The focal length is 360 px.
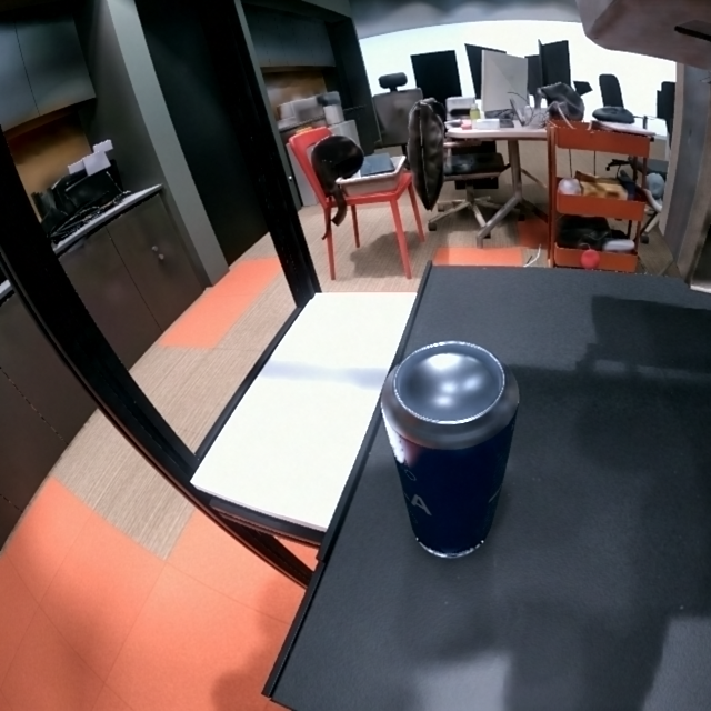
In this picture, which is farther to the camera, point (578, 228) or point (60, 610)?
point (578, 228)

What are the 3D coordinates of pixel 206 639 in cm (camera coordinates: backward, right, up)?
(-70.0, -40.4, -76.8)

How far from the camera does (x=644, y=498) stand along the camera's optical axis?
0.577 feet

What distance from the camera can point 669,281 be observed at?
33.2 centimetres

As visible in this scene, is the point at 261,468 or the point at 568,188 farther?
the point at 568,188

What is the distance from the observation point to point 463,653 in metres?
0.144

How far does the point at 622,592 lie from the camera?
13.8 cm

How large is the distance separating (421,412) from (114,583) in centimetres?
132.4

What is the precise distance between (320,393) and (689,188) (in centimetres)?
35.7

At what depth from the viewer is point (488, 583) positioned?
0.567 ft

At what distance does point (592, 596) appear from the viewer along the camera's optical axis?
14.5cm

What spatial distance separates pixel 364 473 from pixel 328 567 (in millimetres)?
75

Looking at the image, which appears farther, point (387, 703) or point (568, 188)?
point (568, 188)

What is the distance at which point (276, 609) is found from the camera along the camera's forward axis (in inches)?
29.86

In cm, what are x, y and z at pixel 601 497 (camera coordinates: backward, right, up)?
(-19.0, 16.6, -9.5)

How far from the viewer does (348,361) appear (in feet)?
1.191

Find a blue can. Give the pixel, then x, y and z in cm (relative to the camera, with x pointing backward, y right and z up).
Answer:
(463, 396), at (-12.9, 4.0, -1.5)

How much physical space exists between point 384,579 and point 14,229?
0.316m
